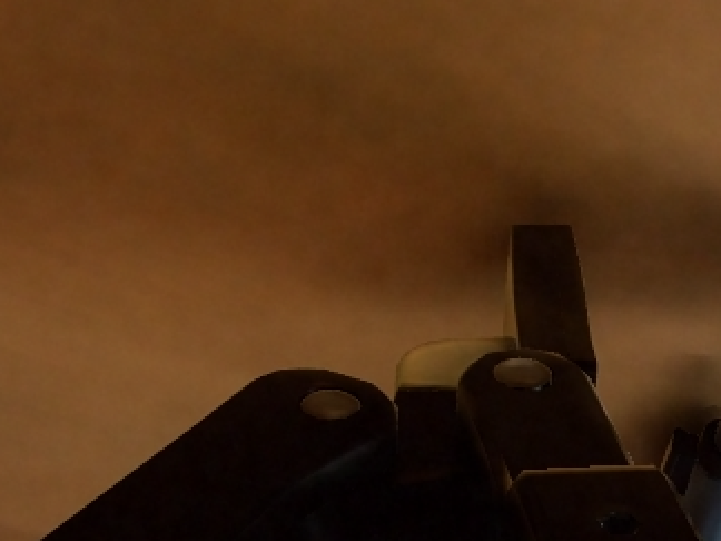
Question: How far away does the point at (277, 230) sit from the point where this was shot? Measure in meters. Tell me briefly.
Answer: About 0.173 metres from the camera.

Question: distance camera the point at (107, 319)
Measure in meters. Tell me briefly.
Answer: Close to 0.185 metres.

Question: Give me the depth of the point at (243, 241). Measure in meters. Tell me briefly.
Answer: 0.174 metres.

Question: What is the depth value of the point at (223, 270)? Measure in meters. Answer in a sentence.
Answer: The camera is 0.178 metres from the point at (223, 270).

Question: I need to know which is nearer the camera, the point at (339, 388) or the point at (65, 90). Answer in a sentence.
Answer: That's the point at (339, 388).

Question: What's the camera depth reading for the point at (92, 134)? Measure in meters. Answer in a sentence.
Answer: It's about 0.163 metres away.

